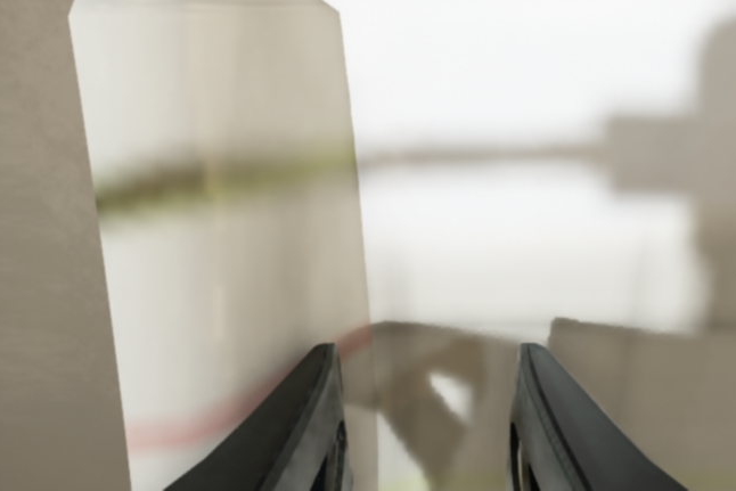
Find: distance between gripper tips and point column 512, row 23. (Unit: cm) Use a full sentence. Answer: Point column 512, row 23 is located 5.7 centimeters from the end effector's fingertips.
